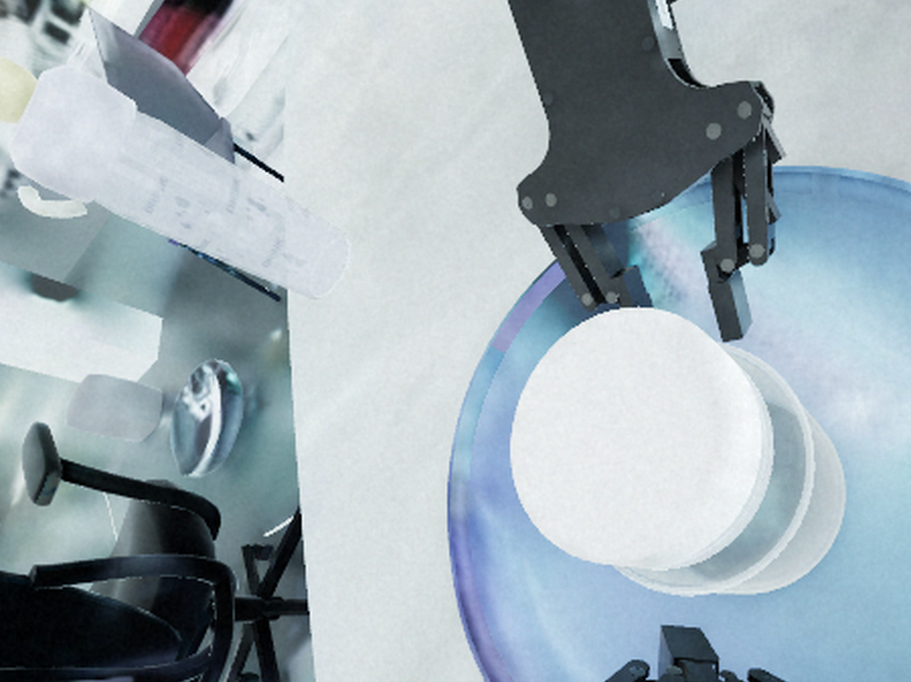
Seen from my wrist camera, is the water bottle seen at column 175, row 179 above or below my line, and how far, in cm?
21.5 centimetres up.
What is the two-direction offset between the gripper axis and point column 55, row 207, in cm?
33.2 centimetres left; 18.6 centimetres up.
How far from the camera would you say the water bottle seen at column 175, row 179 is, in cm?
Roughly 36.9 centimetres.
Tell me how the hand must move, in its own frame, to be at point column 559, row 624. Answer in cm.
3.7 centimetres left; 2.4 centimetres down; 6.9 centimetres forward.
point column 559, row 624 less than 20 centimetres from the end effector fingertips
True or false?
True.
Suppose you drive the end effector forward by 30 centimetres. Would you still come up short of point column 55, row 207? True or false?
False.
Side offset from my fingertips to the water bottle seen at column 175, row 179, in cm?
28.8 centimetres left.
